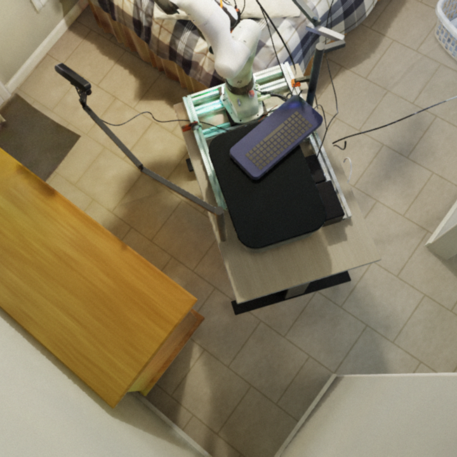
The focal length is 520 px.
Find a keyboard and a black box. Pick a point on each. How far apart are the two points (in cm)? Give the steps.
Keyboard: pixel (299, 122), depth ≈ 212.6 cm
Black box: pixel (254, 212), depth ≈ 207.5 cm
Offset in the image plane ≈ 41.6 cm
Depth offset = 212.6 − 207.5 = 5.1 cm
Total distance = √(offset in the image plane² + depth offset²) = √(41.6² + 5.1²) = 41.9 cm
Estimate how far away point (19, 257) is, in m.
2.25
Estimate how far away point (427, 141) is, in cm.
297.4
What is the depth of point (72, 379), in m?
2.12
